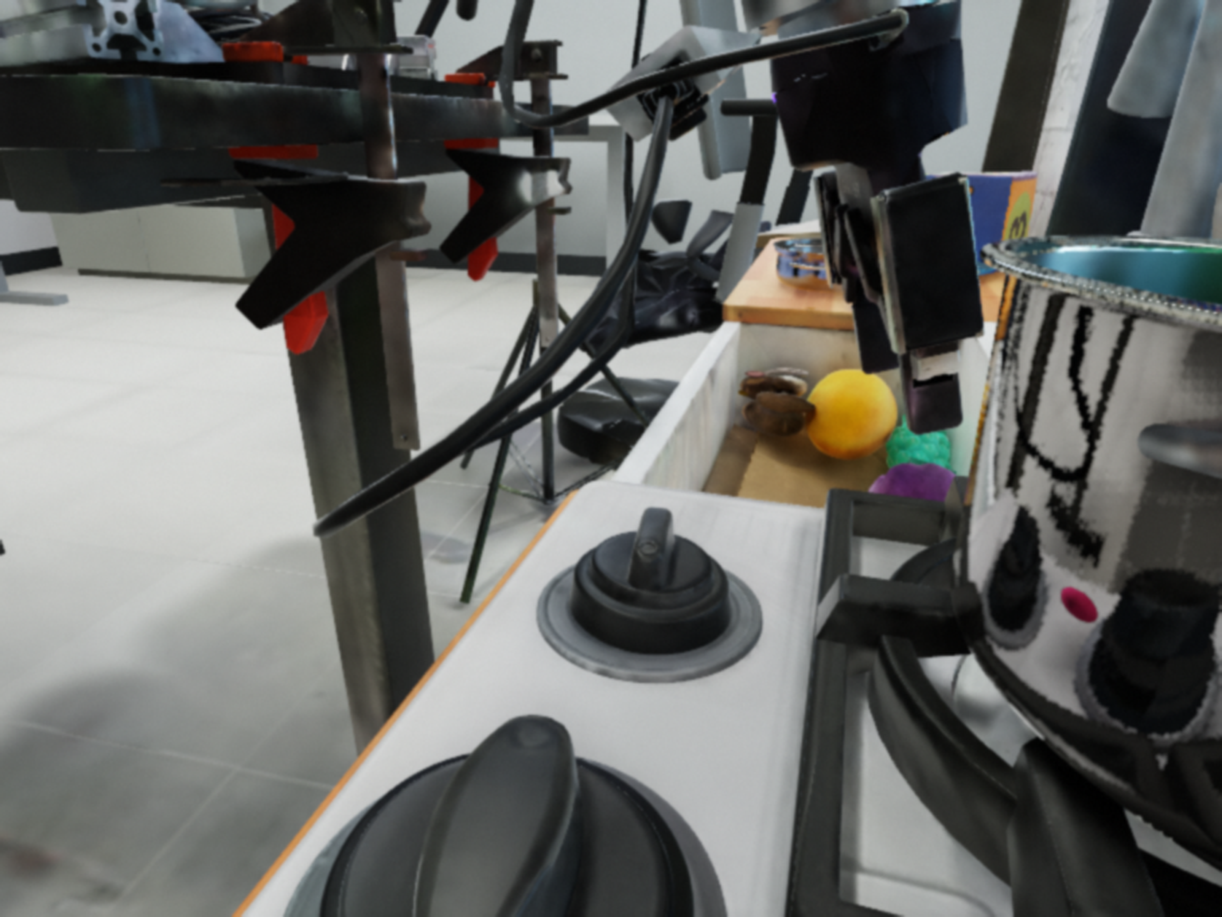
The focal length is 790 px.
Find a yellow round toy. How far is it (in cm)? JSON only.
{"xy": [844, 397], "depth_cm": 50.8}
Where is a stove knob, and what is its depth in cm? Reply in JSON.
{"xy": [651, 597], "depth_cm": 16.1}
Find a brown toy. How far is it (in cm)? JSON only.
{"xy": [764, 389], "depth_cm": 53.6}
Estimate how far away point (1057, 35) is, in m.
0.725
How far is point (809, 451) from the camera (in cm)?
55.2
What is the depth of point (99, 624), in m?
1.177
